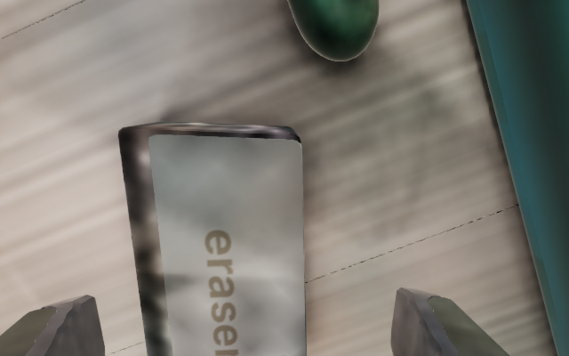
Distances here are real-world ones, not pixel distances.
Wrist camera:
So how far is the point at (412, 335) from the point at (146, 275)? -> Looks like 8.6 centimeters.
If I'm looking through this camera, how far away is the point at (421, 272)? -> I'd say 14.2 centimeters.
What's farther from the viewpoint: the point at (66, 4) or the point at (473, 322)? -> That would be the point at (66, 4).
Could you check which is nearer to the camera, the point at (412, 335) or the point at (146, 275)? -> The closer one is the point at (412, 335).
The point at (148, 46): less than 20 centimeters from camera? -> Yep.
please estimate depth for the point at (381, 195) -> Looks like 13.2 centimeters.
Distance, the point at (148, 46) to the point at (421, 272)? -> 15.4 centimeters or so.
